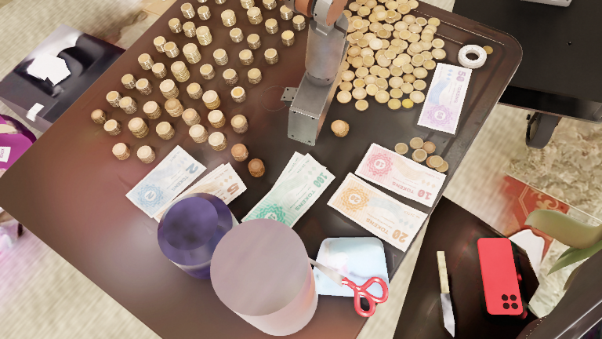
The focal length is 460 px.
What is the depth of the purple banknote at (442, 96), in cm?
81.8
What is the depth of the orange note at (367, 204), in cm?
74.6
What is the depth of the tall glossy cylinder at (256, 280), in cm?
52.6
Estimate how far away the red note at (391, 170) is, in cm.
76.7
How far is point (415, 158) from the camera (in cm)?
78.1
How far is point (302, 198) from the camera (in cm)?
77.3
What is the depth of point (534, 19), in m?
1.333
